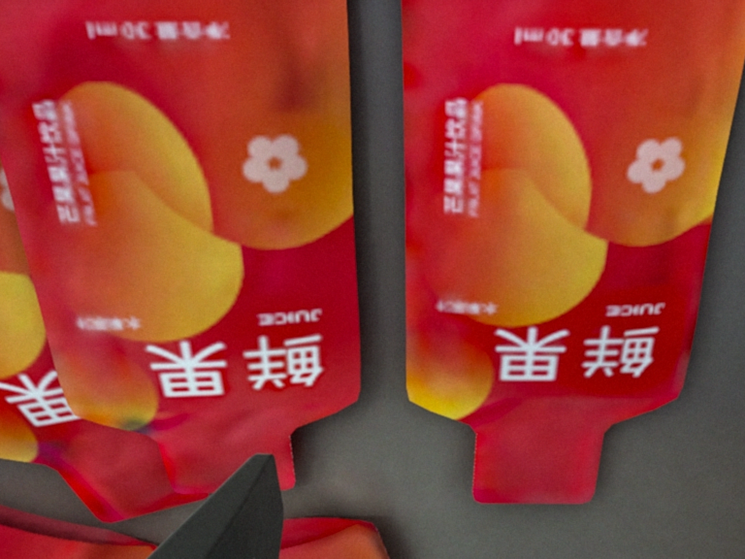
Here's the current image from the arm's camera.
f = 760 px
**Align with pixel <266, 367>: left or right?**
left

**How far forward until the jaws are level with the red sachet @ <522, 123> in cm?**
6.0

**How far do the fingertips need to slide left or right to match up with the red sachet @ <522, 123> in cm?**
0.1 to the left

